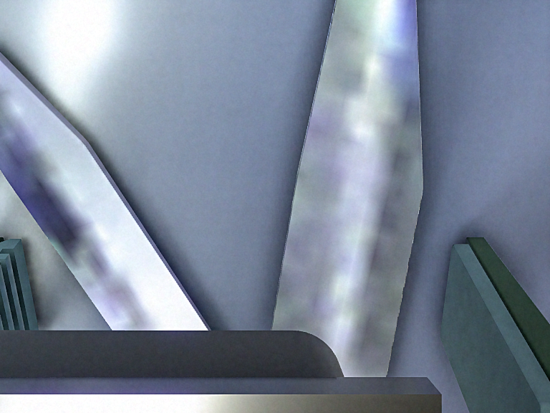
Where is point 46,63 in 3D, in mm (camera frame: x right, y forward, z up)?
(-40, 110, 25)

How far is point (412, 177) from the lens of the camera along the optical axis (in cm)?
10.3

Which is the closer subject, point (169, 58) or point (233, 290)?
point (169, 58)

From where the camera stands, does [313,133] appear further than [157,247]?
No

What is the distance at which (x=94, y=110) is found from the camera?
0.373 feet

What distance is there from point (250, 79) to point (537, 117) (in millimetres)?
53

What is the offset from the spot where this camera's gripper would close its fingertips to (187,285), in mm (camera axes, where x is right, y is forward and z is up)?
(-10, 2, 1)

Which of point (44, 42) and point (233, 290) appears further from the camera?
point (233, 290)

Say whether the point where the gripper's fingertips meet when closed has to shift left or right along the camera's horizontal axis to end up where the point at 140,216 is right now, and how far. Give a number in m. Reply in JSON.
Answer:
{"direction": "left", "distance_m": 0.019}

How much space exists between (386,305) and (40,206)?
0.067 meters

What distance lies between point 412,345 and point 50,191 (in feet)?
0.267

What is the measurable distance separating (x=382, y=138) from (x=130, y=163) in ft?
0.158

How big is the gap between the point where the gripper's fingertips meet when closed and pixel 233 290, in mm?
3

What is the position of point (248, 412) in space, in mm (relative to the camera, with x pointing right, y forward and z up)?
(-1, 21, -7)

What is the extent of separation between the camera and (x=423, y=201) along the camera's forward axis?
0.121 m

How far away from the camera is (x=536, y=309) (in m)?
0.100

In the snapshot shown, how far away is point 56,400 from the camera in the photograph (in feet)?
0.068

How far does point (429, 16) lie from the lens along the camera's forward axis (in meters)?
0.107

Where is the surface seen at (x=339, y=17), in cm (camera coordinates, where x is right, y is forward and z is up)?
(1.0, 9.4, 2.9)

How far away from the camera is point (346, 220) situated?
0.107 m

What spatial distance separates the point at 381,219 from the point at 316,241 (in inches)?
0.47

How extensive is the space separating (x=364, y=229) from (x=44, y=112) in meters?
0.060

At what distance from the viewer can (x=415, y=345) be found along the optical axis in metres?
0.136

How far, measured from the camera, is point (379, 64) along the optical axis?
3.80 inches
